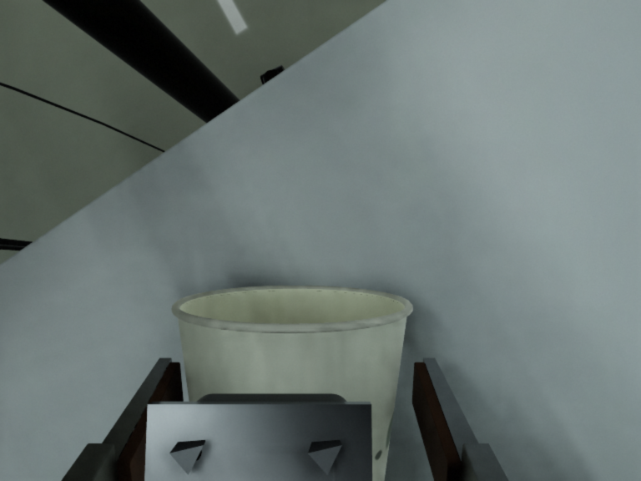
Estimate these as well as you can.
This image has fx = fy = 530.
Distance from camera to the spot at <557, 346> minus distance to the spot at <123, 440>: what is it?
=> The spot at <557, 346> is 54 millimeters farther back.
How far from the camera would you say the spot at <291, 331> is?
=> About 130 millimeters.
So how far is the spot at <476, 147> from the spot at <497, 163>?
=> That's roughly 10 millimeters.
